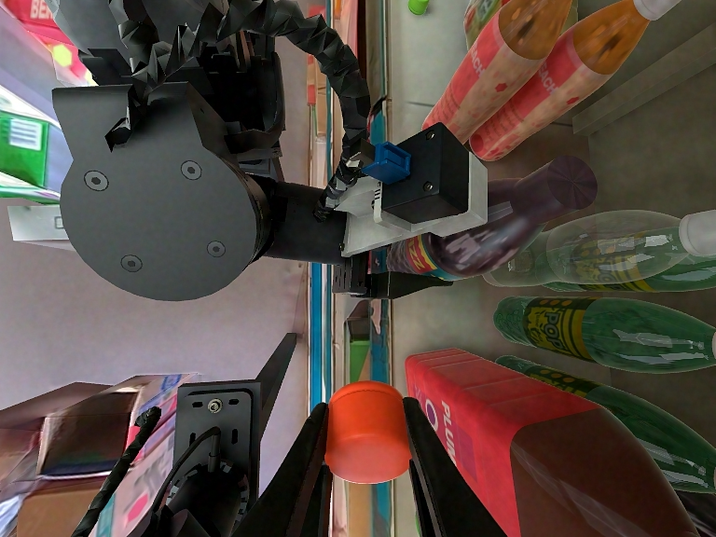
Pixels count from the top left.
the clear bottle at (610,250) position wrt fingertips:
Right 19.8 centimetres / up 1.8 centimetres / forward 12.5 centimetres
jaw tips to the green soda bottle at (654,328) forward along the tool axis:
9.4 centimetres
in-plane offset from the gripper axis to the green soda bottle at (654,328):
Right 22.6 centimetres / down 3.5 centimetres
